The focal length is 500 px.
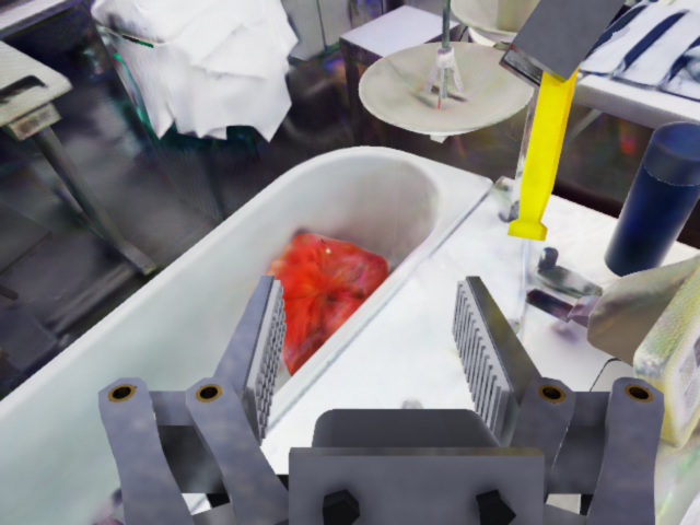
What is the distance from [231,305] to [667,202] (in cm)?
65.4

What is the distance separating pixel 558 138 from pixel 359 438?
6.16 inches

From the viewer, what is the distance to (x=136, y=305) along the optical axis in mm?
755

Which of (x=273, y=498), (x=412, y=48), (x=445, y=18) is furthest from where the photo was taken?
(x=412, y=48)

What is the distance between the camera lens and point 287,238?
91.7cm

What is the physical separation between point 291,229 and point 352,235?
0.14 m

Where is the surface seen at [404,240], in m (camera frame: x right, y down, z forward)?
(0.103, -0.043, 0.948)

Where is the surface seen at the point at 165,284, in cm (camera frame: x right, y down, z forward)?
(-28.8, 3.5, 78.0)

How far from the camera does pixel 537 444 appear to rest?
0.337 feet

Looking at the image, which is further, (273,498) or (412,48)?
(412,48)

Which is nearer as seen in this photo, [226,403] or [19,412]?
[226,403]

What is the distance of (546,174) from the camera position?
18.2cm

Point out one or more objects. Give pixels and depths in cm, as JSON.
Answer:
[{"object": "dark blue tumbler", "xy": [636, 234], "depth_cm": 58.3}, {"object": "yellow rod", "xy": [545, 140], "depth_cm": 18.1}]

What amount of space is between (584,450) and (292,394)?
1.648ft

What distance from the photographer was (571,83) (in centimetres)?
17.9

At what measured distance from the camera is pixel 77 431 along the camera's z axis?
734 mm

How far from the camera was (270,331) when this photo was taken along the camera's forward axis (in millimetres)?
149

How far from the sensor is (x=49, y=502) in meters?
0.73
